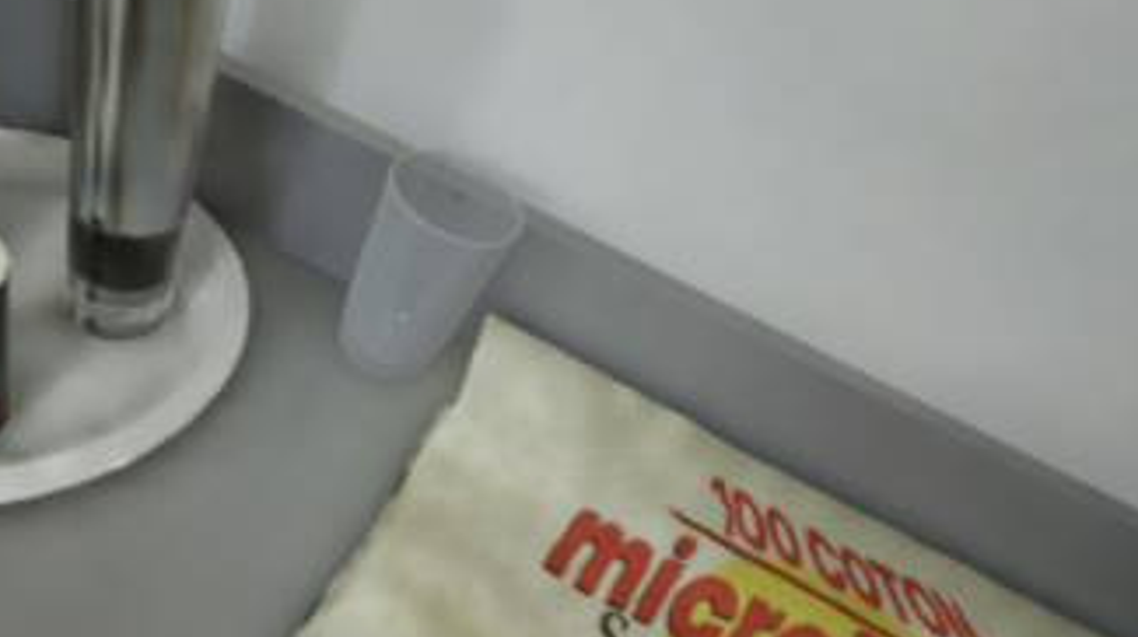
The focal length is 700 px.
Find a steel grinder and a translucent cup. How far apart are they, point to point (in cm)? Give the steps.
Steel grinder: at (131, 267), depth ≈ 31.5 cm
Translucent cup: at (421, 306), depth ≈ 35.2 cm
Offset across the image ≈ 12.9 cm
Depth offset = 35.2 - 31.5 = 3.7 cm
Distance = sqrt(offset across the image^2 + depth offset^2) = sqrt(12.9^2 + 3.7^2) = 13.4 cm
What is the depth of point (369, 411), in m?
0.381
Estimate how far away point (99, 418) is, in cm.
31.6
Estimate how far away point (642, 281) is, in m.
0.396
